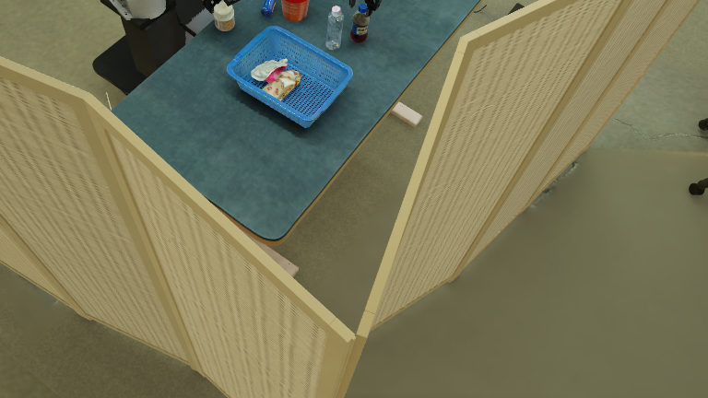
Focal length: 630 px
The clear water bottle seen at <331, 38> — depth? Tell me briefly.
2.18 m or so.

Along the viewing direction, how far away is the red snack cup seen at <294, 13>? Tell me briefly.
Estimated at 2.24 m.

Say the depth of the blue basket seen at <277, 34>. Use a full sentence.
The camera is 2.13 m from the blue basket seen at <277, 34>.

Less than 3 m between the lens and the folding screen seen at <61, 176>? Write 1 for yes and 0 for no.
1

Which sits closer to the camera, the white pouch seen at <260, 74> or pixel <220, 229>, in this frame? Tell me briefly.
Pixel <220, 229> is closest.

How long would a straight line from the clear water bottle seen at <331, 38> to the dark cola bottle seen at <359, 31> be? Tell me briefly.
About 0.11 m, straight-line.

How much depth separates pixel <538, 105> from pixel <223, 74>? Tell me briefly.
Roughly 0.62 m.

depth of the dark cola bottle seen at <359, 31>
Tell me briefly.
Depth: 2.21 m.

